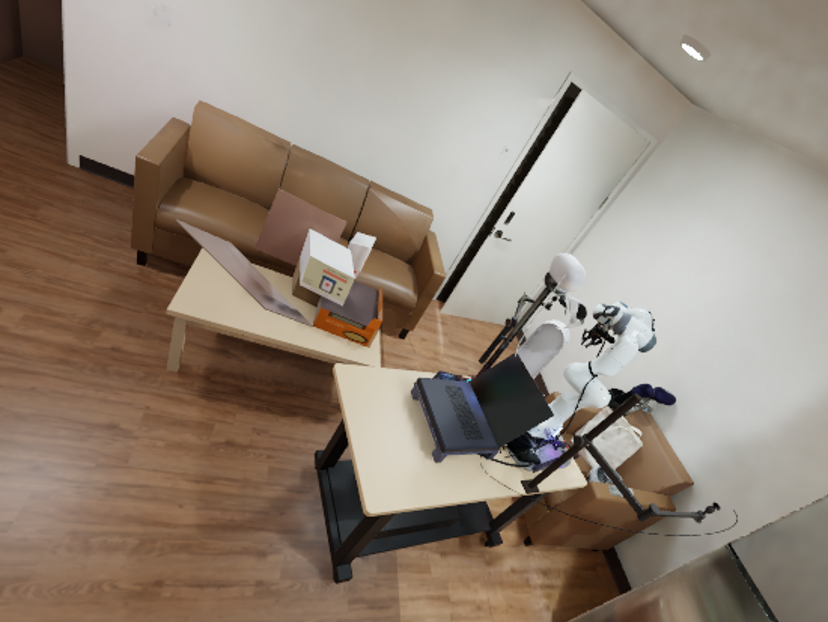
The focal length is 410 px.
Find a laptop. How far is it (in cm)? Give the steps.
Location: (456, 411)
Edge pixels: (429, 421), (540, 392)
Size in the image = sqrt((540 - 429)^2 + (421 - 392)^2) = 115 px
Real size ≈ 49.2 cm
Distance = focal length * real size / size in the image = 410 * 49.2 / 115 = 175.4 cm
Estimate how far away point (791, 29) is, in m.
1.249
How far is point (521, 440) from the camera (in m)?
1.932
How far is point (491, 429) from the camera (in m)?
1.780
